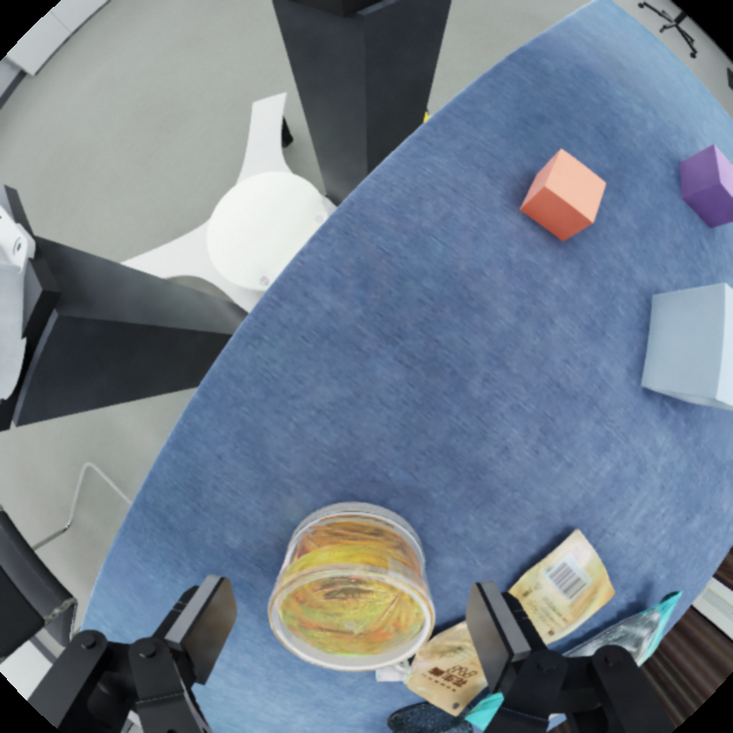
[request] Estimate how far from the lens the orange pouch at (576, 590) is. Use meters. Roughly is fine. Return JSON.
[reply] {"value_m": 0.17}
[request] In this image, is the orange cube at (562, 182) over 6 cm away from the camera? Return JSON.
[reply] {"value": true}
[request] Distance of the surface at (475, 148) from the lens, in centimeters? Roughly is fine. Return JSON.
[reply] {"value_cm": 17}
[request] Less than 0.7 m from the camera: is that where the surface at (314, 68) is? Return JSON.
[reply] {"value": true}
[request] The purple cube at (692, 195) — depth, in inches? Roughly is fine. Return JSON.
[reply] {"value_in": 6}
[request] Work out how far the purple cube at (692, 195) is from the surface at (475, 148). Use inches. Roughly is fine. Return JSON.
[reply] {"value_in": 8}
